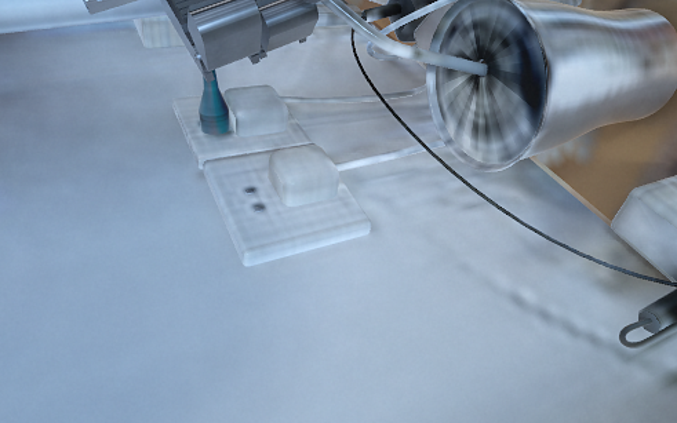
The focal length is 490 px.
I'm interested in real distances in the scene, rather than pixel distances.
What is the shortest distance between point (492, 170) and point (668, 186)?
9.3 cm

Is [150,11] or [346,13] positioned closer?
[346,13]

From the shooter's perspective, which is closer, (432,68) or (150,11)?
(432,68)

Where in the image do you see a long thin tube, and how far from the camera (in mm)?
(375, 35), 206 mm

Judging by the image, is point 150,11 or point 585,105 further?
point 150,11

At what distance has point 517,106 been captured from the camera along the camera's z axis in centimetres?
21.8

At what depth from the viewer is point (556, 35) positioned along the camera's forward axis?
203mm

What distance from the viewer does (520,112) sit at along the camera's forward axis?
218mm

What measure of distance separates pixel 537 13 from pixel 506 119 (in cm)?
4.8

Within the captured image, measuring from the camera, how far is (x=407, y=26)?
32.7 centimetres

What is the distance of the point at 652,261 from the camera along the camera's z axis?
23.8 cm

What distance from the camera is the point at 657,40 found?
0.242 m

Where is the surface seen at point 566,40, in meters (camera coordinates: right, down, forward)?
(0.099, -0.074, 0.205)

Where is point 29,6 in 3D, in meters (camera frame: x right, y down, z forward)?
(-0.208, -0.139, 0.341)

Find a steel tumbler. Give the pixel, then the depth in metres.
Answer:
[641, 54], 0.235 metres

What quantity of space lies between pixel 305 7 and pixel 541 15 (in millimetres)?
101

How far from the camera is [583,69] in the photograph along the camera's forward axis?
20.9 cm

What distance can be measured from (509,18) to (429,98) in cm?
6.9

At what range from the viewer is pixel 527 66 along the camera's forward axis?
0.208 metres
